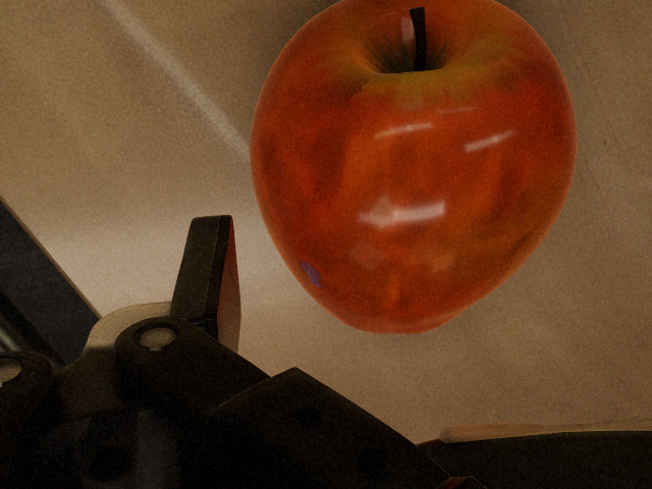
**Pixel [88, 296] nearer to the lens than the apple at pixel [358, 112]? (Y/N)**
N.

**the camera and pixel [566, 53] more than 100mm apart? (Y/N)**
Y.

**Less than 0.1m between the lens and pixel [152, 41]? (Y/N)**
N.

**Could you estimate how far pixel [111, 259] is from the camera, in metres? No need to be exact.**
0.25m from the camera.

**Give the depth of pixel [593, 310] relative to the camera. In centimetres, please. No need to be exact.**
Roughly 27cm from the viewpoint.

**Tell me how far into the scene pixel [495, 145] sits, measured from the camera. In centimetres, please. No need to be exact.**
Estimated at 16cm.

